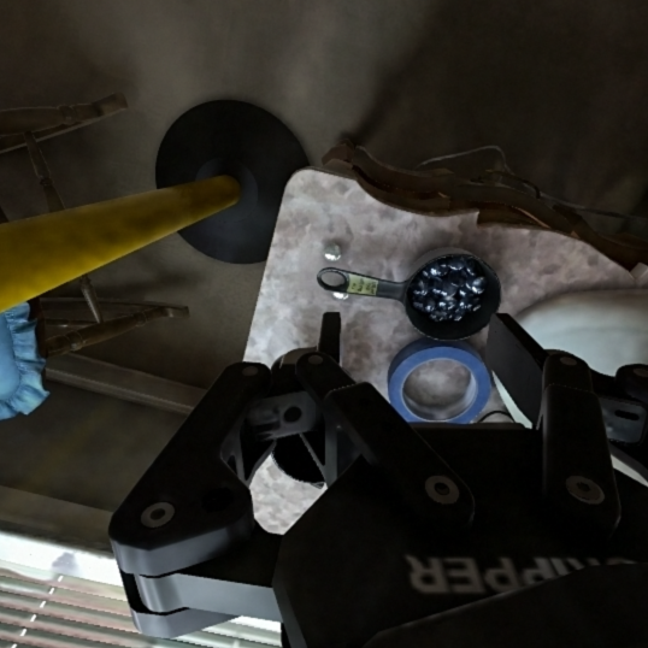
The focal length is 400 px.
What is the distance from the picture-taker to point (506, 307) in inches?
15.54

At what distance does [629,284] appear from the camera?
372 mm

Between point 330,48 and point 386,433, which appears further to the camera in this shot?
point 330,48

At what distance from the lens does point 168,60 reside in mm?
812

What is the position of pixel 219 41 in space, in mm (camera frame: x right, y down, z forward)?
(-207, -564, 787)

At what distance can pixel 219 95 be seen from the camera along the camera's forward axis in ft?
2.724

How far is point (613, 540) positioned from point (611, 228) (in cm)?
103.1

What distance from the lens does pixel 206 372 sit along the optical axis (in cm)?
114.7

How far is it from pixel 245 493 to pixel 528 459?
0.059 m

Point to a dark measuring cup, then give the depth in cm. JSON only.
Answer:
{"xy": [445, 330], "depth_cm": 38.7}

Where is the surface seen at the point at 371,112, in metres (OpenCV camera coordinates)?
(0.100, -0.442, 0.813)

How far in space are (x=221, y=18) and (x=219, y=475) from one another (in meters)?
0.949

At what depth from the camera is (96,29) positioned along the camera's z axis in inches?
31.53

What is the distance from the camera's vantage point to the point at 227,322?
1.069m

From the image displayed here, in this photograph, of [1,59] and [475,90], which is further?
[1,59]

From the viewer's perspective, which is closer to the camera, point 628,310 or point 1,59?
point 628,310

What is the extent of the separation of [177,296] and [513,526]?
1067 mm

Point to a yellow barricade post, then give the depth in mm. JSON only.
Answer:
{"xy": [231, 217], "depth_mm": 869}

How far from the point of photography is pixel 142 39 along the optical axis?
800 mm
